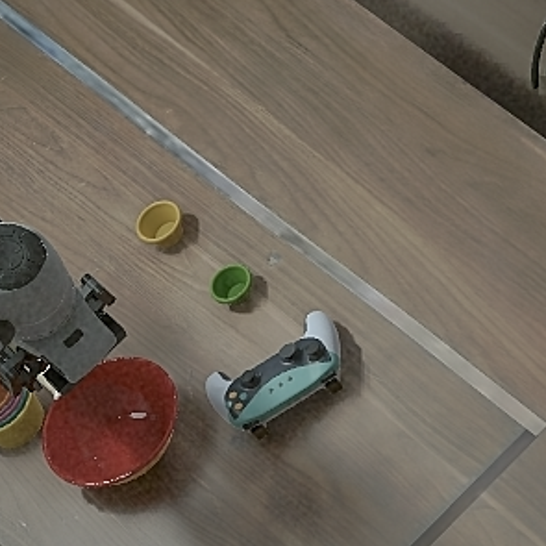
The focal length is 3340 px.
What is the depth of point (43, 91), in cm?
401.4
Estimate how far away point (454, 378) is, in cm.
355.6
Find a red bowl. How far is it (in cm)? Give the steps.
Position in the image: (123, 411)
Endpoints: (55, 473), (170, 377)
Size in the image = sqrt((170 - 55)**2 + (473 - 377)**2) = 150 px
Physical size ~ 16.2 cm
Depth = focal length * physical size / size in the image = 3340 * 16.2 / 150 = 360.7 cm
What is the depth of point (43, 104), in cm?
400.3
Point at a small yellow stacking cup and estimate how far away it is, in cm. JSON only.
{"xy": [160, 226], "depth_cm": 382.3}
